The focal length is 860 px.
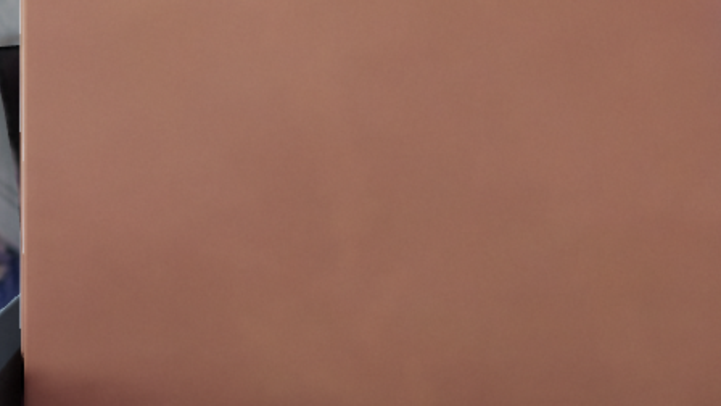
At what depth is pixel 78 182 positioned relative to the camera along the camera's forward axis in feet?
0.238

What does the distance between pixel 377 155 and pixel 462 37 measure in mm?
13

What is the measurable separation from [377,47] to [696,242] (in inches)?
1.25

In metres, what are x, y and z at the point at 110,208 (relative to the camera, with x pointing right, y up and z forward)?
(-0.021, 0.000, 0.073)

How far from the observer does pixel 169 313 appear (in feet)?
0.237

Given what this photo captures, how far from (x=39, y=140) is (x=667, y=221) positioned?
5.4 centimetres

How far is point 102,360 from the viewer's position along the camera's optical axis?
7.2 centimetres

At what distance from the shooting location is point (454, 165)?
0.073m

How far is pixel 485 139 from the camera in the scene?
0.073 meters

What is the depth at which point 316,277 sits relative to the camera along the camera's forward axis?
0.238ft

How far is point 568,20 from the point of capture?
0.074 metres

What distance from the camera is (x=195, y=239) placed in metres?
0.073

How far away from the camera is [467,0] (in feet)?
0.242

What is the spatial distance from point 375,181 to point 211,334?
19 mm

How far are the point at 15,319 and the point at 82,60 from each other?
0.025m

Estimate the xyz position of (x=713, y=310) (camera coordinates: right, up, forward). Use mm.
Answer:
(30, -9, 73)

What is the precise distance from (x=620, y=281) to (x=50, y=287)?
48 mm

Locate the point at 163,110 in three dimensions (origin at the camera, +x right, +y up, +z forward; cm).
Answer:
(-1.7, 0.8, 7.3)
